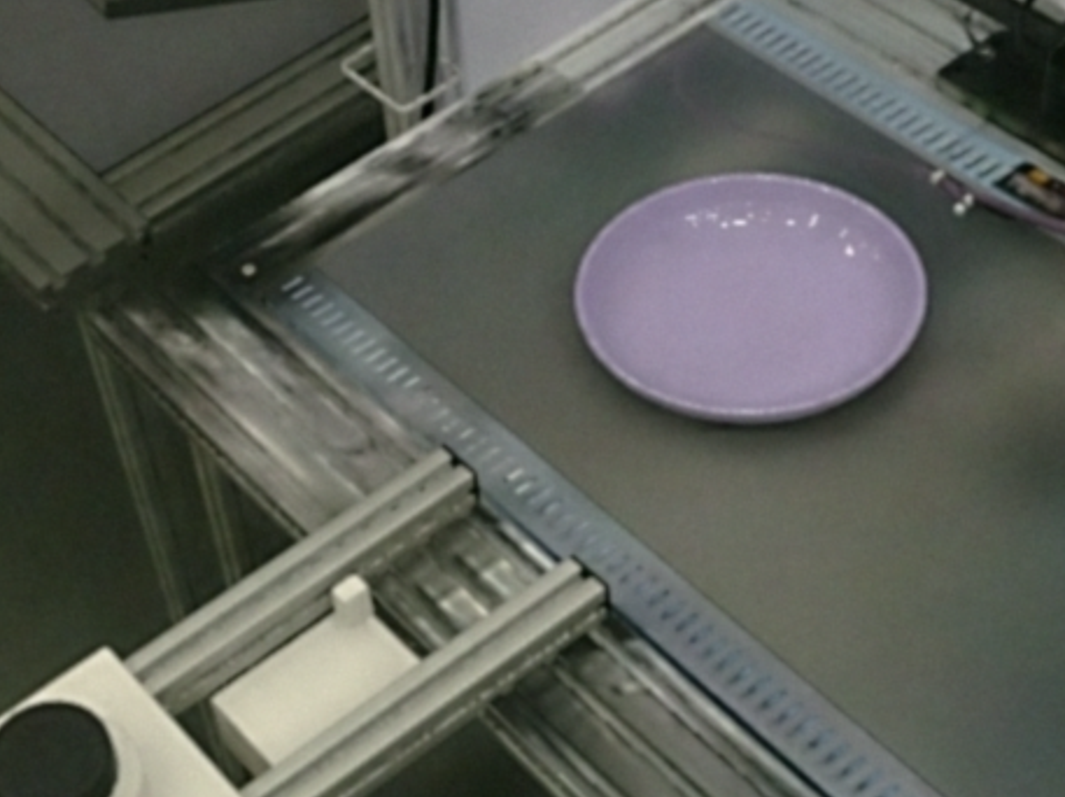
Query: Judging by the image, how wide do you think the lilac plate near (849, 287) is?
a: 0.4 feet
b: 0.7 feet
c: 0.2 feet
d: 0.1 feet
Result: b
